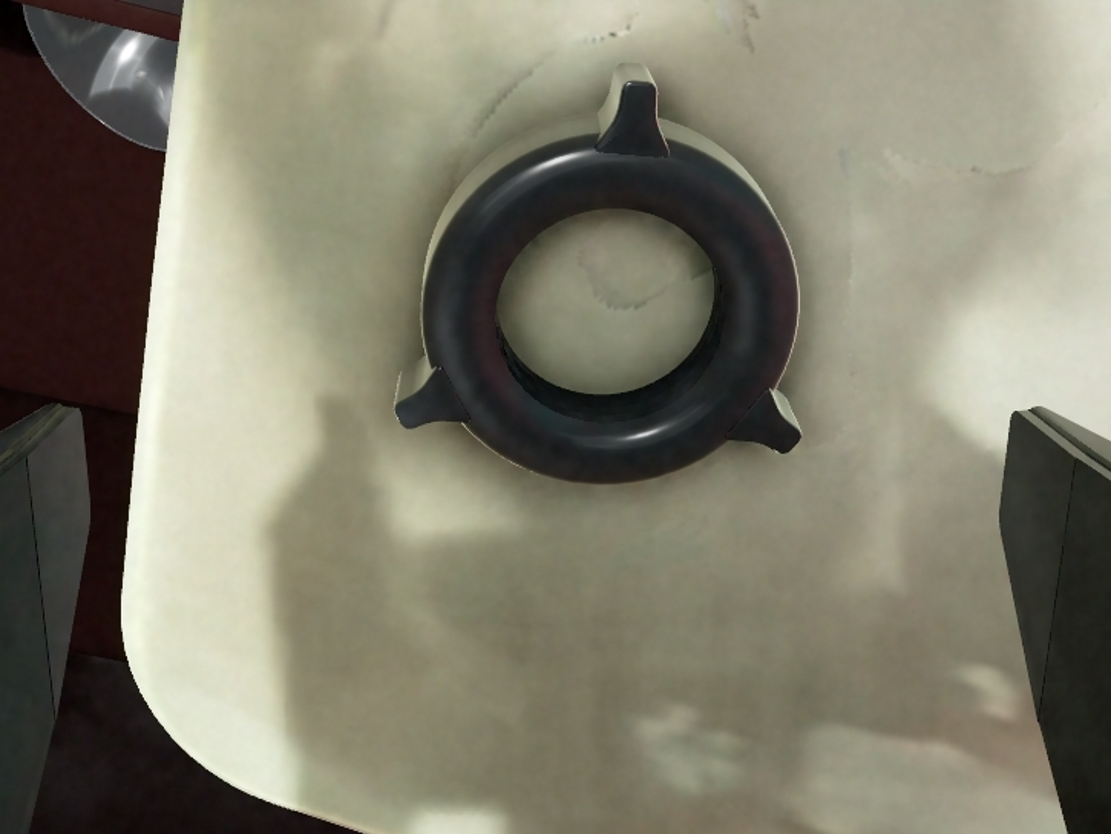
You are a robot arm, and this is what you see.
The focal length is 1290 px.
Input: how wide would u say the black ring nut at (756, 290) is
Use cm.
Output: I'd put it at 5.2 cm.
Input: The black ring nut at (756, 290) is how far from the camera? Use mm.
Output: 179 mm, roughly.
